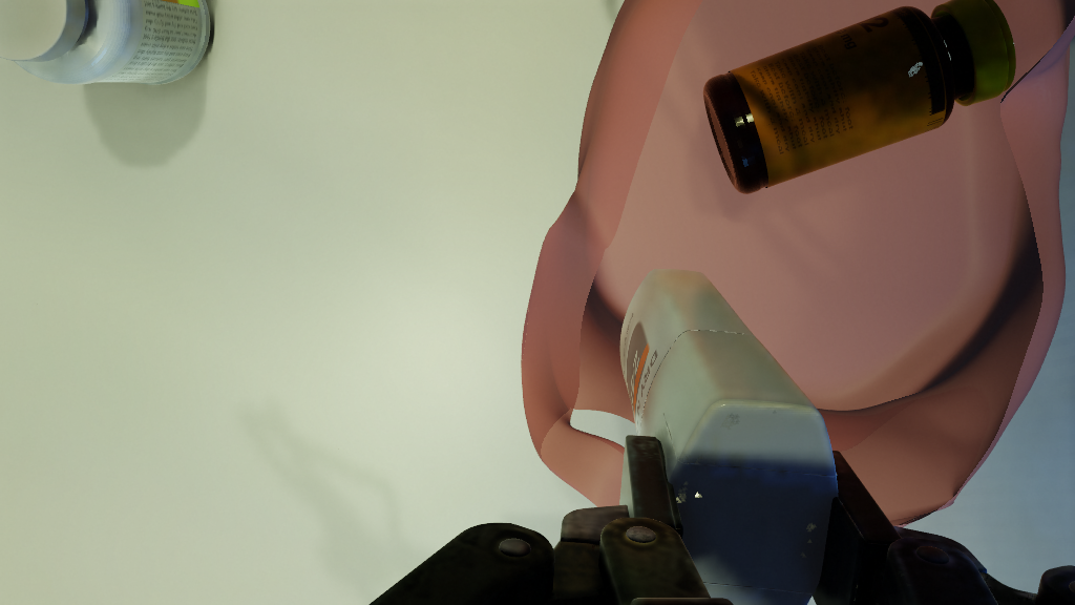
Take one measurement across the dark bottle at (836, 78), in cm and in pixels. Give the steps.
Actual size: about 4.8 cm
Edge pixels: (821, 36), (863, 154)
Size in the image = sqrt((863 - 821)^2 + (154 - 36)^2) = 125 px
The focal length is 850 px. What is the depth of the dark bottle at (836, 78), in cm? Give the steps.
Distance = focal length * actual size / size in the image = 850 * 4.8 / 125 = 32.6 cm
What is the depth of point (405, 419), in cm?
41.2
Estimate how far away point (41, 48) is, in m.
0.286
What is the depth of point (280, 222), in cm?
39.2
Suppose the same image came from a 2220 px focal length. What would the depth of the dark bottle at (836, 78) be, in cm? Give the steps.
Distance = focal length * actual size / size in the image = 2220 * 4.8 / 125 = 85.2 cm
